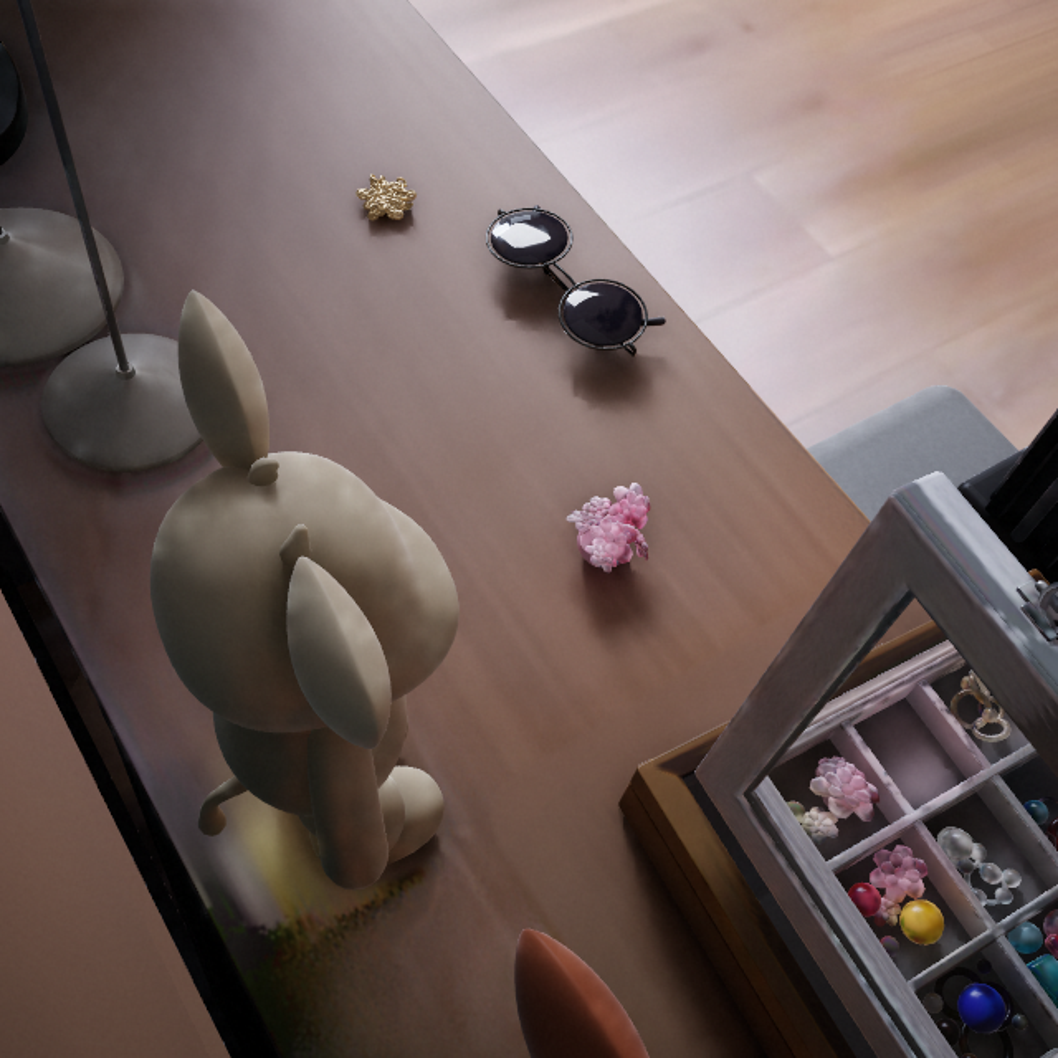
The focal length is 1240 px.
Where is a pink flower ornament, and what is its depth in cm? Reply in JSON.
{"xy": [602, 534], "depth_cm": 63.1}
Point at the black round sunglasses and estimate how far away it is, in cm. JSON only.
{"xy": [600, 305], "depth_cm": 71.6}
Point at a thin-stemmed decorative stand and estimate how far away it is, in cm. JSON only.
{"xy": [133, 374], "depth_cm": 64.3}
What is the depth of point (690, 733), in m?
0.601
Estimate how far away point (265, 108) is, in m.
0.806
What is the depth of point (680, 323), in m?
0.748
